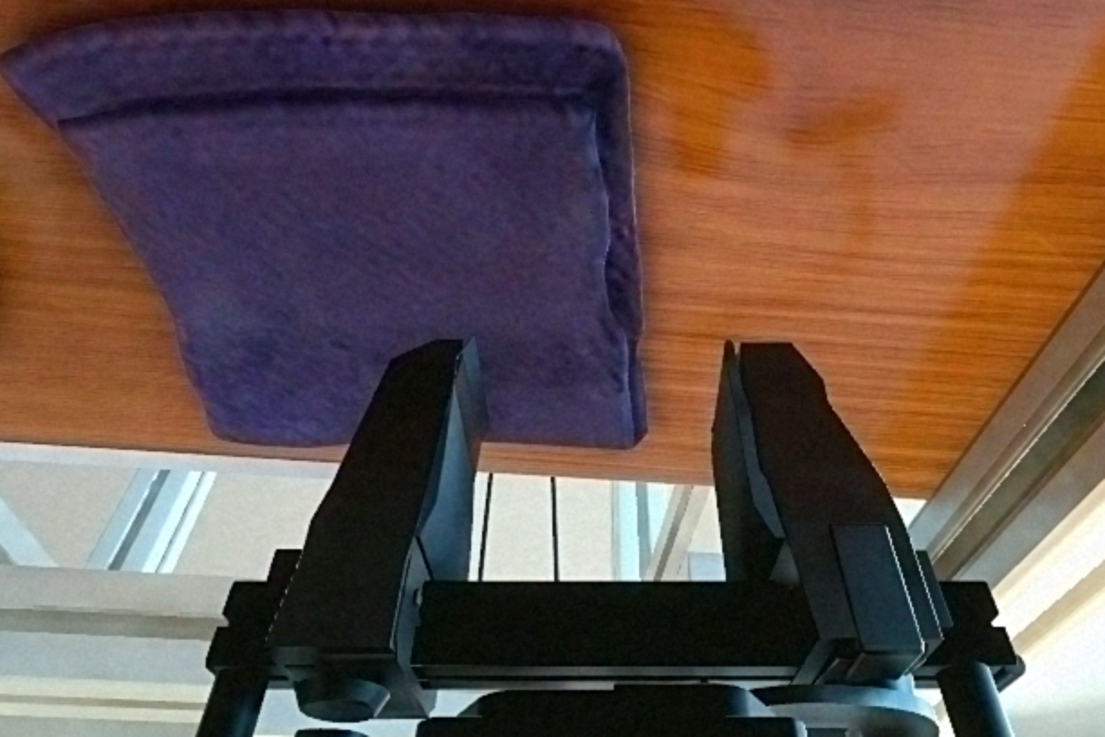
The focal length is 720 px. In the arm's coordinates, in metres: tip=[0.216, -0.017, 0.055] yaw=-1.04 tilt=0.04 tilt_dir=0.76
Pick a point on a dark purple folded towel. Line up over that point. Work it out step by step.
Dark purple folded towel: at (340, 177)
Going straight down, the gripper lands at: (595, 268)
Gap right in the image ≈ -0.047 m
Gap up in the image ≈ 0.022 m
Image right, in the arm's axes = (cos(yaw), sin(yaw)) = (cos(-1.04), sin(-1.04)) = (0.506, -0.862)
Image up, in the arm's axes = (-sin(yaw), cos(yaw)) = (0.862, 0.506)
Move = gap right · image right + gap up · image up = -0.047 · (0.506, -0.862) + 0.022 · (0.862, 0.506) = (-0.005, 0.052) m
Goal = tip + move = (0.216, -0.017) + (-0.005, 0.052) = (0.211, 0.035) m
Distance to move = √((-0.005)² + 0.052²) = 0.052 m
Lined up before moving (within 0.02 m)? 0.052 ≥ 0.02, so no
